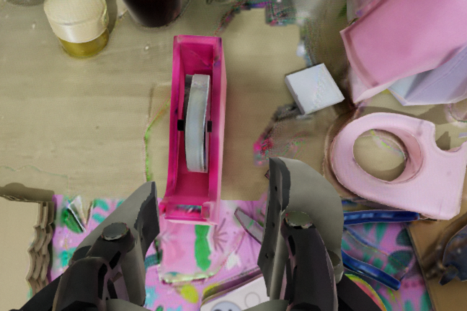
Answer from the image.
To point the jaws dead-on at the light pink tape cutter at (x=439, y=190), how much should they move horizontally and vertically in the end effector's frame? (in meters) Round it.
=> 0.22 m to the right, 0.07 m down
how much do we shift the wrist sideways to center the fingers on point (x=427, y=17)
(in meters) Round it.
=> 0.15 m to the right
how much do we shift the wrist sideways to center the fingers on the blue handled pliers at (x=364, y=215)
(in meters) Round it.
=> 0.15 m to the right
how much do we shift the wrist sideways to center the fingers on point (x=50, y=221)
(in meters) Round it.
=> 0.18 m to the left
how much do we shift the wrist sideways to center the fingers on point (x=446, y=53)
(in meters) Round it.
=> 0.17 m to the right
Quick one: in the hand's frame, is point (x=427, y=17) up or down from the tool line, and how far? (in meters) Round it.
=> 0.08 m up
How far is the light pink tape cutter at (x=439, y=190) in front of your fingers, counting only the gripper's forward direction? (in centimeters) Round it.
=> 10 cm
